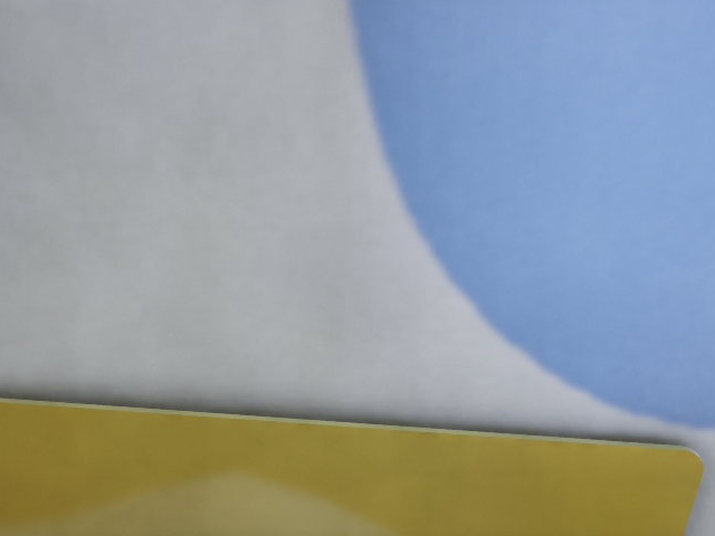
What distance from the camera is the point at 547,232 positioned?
0.288 feet

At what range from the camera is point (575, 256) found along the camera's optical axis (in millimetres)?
89

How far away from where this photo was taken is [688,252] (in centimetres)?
8.9

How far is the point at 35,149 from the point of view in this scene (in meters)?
0.084

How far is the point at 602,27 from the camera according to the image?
0.079 meters

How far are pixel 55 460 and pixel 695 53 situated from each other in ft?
0.265

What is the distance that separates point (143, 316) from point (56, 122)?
0.074ft

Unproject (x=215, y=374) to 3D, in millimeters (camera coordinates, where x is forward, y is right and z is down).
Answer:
(95, -16, 12)

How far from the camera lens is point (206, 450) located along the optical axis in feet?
0.317

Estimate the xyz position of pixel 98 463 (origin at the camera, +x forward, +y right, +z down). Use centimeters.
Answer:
(9.8, -3.0, 2.3)

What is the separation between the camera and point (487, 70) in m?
0.081

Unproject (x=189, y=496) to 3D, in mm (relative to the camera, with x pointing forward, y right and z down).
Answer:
(100, -20, 27)

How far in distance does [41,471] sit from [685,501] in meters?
0.075

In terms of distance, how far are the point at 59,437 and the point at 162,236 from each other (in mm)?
28

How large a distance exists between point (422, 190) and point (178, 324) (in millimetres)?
31

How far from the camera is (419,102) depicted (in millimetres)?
82

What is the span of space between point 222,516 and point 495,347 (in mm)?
38

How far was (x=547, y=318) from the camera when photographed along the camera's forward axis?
0.092 metres
